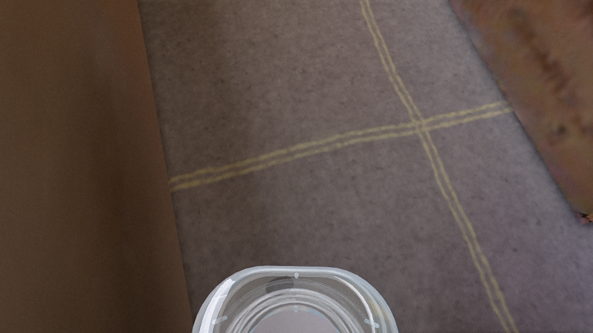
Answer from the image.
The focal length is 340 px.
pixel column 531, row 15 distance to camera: 16.0 cm.
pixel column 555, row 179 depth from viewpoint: 17.3 cm.
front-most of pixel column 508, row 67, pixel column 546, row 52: Pixel column 546, row 52.
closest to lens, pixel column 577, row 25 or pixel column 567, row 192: Pixel column 577, row 25.
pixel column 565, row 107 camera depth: 15.7 cm.
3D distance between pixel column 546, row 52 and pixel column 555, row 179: 6.4 cm.
